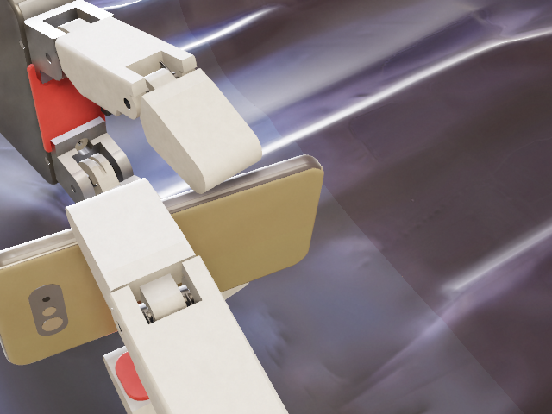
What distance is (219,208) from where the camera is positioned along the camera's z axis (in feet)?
1.170

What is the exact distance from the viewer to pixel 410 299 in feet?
2.066

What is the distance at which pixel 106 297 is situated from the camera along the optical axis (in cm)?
29.4

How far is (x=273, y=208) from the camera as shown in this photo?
14.89 inches

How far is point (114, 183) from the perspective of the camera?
0.483 metres

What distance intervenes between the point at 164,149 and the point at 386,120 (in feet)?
1.436

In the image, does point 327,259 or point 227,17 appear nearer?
point 327,259

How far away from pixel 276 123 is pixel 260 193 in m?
0.387

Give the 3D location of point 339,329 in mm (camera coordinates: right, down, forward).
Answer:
(50, 97, 608)

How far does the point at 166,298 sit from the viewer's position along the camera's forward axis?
0.919ft

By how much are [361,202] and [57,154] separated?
308 mm

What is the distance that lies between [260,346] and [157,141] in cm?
27.7

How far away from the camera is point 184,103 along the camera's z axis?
350 mm

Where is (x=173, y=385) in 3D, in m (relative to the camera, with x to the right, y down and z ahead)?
(-0.035, 0.060, 0.257)

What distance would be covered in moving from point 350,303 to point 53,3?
0.335 m

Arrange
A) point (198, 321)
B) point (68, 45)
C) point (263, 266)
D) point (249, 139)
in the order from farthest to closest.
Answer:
point (263, 266) → point (68, 45) → point (249, 139) → point (198, 321)

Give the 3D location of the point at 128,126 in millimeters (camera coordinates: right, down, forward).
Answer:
(-143, -78, 737)

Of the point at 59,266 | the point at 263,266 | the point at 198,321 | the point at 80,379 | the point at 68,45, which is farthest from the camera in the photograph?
the point at 80,379

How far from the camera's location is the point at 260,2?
86.0 centimetres

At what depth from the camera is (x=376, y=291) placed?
2.076 feet

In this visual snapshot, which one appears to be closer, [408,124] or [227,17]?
[408,124]

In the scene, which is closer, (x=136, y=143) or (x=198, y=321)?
(x=198, y=321)

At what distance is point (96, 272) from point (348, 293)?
1.190 feet
